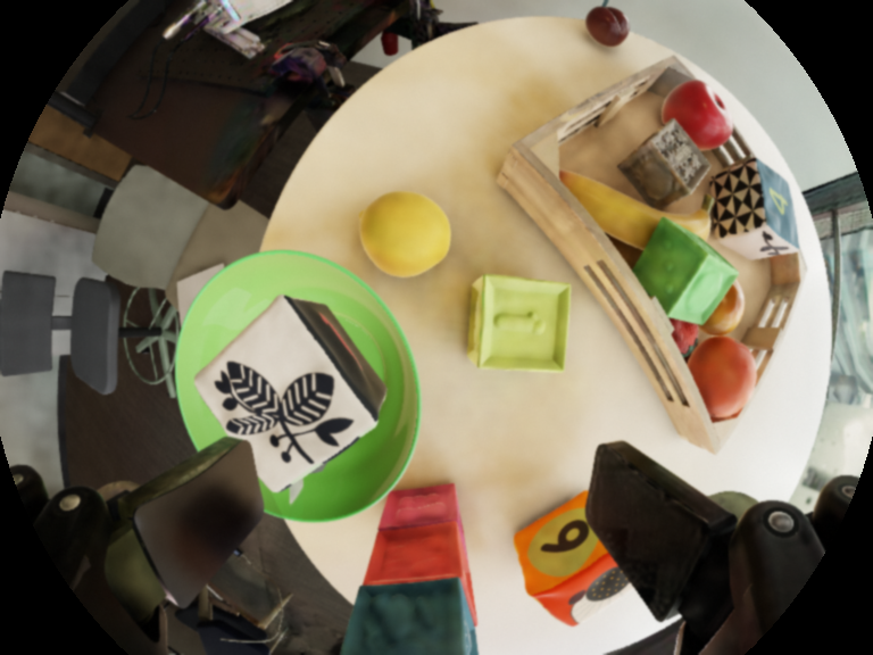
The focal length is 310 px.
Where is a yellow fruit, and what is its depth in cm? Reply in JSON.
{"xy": [392, 217], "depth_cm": 17.3}
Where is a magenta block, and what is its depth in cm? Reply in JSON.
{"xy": [402, 510], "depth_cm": 19.6}
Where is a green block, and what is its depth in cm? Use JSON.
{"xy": [667, 262], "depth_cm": 17.3}
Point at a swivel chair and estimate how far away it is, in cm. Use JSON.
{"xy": [91, 293], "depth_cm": 65.6}
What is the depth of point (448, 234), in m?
0.189
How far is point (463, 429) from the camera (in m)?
0.226
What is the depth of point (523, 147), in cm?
17.0
